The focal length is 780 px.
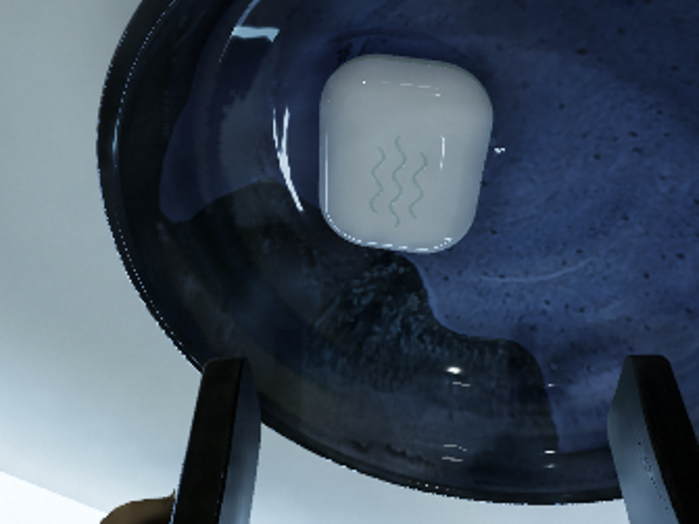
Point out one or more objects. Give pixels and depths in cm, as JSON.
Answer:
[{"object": "white case", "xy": [405, 134], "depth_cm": 19.8}]

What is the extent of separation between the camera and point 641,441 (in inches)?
4.75

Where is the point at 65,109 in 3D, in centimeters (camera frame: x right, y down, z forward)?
(-9.3, -5.0, 26.3)

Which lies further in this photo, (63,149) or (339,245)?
(63,149)

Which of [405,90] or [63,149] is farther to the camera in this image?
[63,149]

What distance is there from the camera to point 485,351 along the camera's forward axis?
25.6cm

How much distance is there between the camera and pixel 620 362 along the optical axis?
23.9 cm

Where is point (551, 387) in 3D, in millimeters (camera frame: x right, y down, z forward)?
(65, 40, 248)

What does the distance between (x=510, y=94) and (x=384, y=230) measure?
0.050 meters

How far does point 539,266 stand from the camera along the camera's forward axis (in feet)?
0.794

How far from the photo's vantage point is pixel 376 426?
0.807 feet

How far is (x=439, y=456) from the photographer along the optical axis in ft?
0.804

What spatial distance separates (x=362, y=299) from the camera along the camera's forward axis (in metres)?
0.254

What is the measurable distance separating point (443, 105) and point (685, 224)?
0.260ft

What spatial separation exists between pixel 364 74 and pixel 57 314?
0.678 feet

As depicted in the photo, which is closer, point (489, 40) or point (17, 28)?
point (489, 40)

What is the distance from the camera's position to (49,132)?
27.2 centimetres
